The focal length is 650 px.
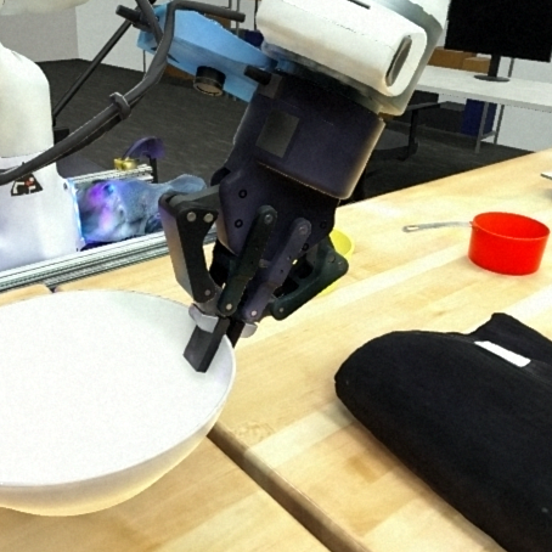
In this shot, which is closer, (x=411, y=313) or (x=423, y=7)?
(x=423, y=7)

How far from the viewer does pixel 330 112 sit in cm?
32.8

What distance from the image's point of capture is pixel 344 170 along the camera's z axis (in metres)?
0.343

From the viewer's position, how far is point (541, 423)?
16.99 inches

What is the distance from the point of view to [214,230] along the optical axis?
0.875 meters

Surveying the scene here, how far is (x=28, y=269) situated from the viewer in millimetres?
733

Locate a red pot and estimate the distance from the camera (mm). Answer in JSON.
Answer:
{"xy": [507, 251], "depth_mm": 736}

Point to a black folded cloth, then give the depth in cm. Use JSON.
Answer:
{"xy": [525, 452], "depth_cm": 41.1}

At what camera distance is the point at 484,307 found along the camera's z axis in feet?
2.226

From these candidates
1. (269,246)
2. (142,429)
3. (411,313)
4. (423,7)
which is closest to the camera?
(423,7)

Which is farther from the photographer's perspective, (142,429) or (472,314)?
(472,314)

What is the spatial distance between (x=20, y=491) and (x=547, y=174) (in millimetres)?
953

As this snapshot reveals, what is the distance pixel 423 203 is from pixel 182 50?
64.6 centimetres

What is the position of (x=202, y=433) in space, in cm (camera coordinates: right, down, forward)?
(-3.6, 7.7, 31.6)

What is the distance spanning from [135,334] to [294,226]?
5.30 inches

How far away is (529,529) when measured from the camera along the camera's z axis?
1.233ft

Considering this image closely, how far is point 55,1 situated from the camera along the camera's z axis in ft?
2.254

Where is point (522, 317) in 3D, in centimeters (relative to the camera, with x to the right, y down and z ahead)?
(25.1, 4.3, 66.2)

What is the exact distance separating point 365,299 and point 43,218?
38.2cm

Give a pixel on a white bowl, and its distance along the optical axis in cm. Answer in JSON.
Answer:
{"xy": [56, 373], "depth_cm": 41.2}
